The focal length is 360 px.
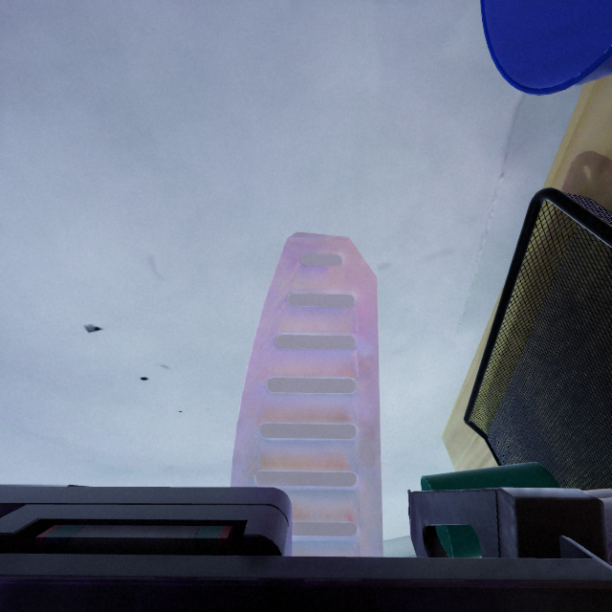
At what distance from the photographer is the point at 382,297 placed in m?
0.34

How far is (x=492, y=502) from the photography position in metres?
0.08

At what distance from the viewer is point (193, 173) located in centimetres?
22.5

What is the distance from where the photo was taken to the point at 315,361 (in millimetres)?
140

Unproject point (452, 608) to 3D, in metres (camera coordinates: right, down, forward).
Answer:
(0.018, 0.038, 0.045)

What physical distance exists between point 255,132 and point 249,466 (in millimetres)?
180

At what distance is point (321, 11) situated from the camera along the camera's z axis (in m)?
0.17

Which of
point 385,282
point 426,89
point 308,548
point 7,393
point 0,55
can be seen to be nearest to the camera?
point 308,548

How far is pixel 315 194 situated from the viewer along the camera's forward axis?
249 millimetres

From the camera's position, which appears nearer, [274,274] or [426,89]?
[274,274]

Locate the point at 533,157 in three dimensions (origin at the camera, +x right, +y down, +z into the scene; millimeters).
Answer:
(160, -105, 253)

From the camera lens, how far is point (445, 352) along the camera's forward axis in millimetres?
443

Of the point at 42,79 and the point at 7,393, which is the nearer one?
the point at 42,79

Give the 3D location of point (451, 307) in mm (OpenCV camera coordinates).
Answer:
(152, 1, 374)

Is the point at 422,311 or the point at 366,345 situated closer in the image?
the point at 366,345

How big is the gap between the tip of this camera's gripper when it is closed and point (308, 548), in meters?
0.01

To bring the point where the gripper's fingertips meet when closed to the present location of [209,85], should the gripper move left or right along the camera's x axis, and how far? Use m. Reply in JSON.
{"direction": "left", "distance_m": 0.046}

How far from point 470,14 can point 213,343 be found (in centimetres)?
31.2

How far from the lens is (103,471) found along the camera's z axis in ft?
1.86

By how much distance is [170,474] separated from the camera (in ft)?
2.04

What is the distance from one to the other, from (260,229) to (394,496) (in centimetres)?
101.9

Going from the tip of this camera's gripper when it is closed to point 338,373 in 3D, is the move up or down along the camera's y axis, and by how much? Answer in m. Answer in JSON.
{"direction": "up", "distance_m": 0.054}

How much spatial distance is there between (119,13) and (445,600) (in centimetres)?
23.1

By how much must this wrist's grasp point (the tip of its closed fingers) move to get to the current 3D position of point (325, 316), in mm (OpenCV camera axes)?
(12, -75, 3)

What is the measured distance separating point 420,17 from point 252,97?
0.307 feet

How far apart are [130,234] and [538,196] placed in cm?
26.9

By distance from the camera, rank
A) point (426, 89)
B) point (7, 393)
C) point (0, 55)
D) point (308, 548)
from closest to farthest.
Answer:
1. point (308, 548)
2. point (0, 55)
3. point (426, 89)
4. point (7, 393)
